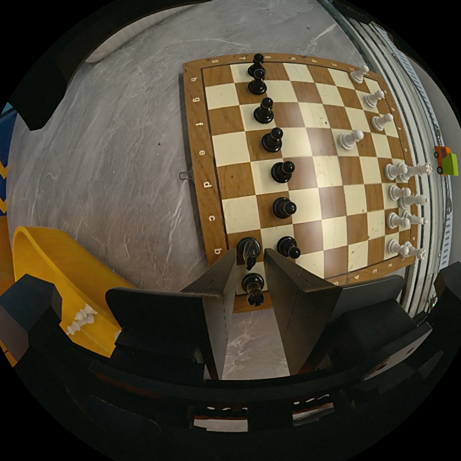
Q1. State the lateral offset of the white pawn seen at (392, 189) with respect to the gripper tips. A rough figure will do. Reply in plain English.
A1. That's 14 centimetres to the right.

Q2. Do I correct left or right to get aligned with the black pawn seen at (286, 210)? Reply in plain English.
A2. Right!

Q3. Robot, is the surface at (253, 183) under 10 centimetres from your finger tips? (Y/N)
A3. Y

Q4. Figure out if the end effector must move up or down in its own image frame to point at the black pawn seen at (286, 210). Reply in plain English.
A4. The answer is up.

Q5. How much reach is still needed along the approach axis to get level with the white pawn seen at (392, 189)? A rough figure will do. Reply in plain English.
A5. About 3 centimetres along the axis.

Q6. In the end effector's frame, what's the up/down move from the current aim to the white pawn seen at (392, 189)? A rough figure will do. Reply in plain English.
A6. I'd say 5 centimetres up.

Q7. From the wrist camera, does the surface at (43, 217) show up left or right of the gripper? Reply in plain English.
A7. It's left for the surface at (43, 217).

